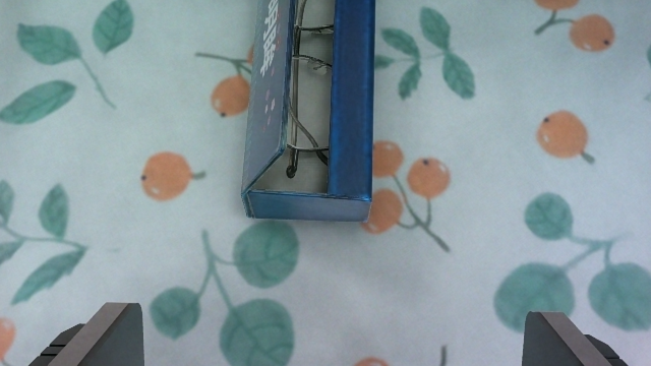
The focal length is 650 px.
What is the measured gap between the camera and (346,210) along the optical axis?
0.942ft

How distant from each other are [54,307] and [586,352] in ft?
0.796

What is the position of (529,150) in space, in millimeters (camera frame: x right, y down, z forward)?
(99, -16, 314)

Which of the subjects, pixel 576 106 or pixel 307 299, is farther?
pixel 576 106

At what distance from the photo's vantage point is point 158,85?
33.1cm

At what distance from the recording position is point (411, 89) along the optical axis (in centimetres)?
32.6

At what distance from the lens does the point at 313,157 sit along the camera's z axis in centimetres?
31.3

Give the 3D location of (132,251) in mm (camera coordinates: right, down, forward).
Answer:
(-90, 32, 301)

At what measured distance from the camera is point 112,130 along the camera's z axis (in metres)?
0.323

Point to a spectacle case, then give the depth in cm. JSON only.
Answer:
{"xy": [337, 198], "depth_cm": 27.1}

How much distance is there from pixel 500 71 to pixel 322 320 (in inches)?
6.05

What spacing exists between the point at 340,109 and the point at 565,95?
0.120 metres

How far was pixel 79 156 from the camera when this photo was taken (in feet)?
1.045

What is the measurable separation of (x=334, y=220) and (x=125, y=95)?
0.125m

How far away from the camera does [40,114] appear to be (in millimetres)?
325

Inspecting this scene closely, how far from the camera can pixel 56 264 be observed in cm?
29.8

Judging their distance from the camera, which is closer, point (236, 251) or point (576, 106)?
point (236, 251)

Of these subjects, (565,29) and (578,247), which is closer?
(578,247)
